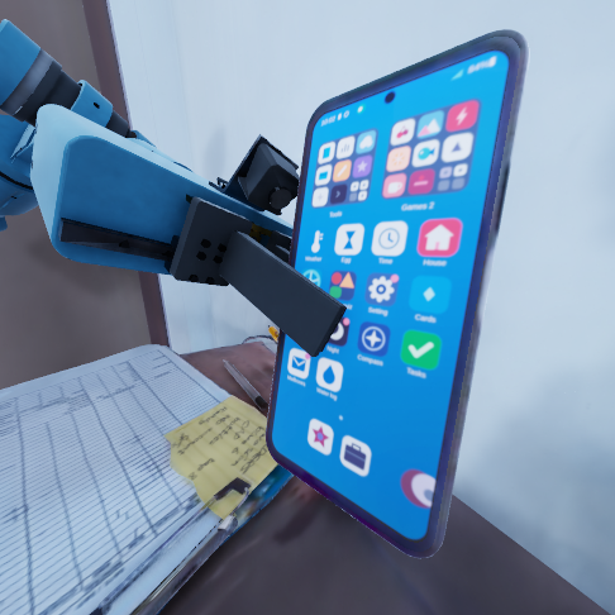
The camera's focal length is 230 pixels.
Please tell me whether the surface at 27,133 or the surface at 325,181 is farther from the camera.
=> the surface at 27,133
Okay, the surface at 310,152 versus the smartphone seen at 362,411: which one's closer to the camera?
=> the smartphone seen at 362,411
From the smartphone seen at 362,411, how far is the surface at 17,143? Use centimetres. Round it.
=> 40 centimetres
